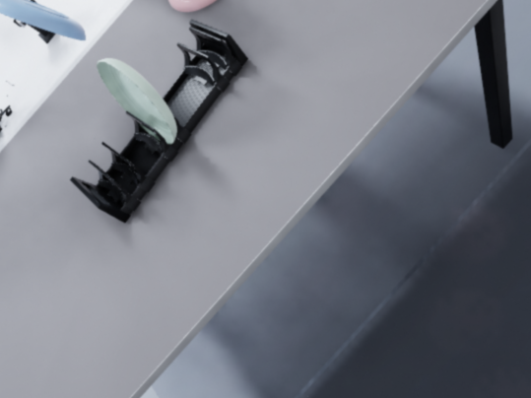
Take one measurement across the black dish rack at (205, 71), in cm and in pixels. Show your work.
True span ~ 41.1 cm
Opposite edges: (95, 204), (225, 32)
Apparent span = sqrt((225 - 95)**2 + (204 - 32)**2) = 216 px
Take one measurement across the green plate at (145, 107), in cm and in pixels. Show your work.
True span ~ 19.7 cm
Opposite edges: (100, 60), (176, 135)
Apparent span = sqrt((176 - 100)**2 + (135 - 60)**2) = 107 px
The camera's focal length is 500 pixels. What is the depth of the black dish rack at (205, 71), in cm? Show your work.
Distance from the camera = focal length * true span / apparent span = 500 * 41.1 / 216 = 95.1 cm
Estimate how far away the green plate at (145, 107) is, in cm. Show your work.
Distance from the camera = focal length * true span / apparent span = 500 * 19.7 / 107 = 92.1 cm
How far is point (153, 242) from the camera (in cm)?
90.8
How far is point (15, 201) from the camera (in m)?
1.165
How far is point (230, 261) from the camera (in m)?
0.812
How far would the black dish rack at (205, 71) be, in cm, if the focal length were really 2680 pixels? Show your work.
Distance from the camera = focal length * true span / apparent span = 2680 * 41.1 / 216 = 509.9 cm
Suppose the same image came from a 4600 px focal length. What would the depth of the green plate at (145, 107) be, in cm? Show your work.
Distance from the camera = focal length * true span / apparent span = 4600 * 19.7 / 107 = 846.9 cm
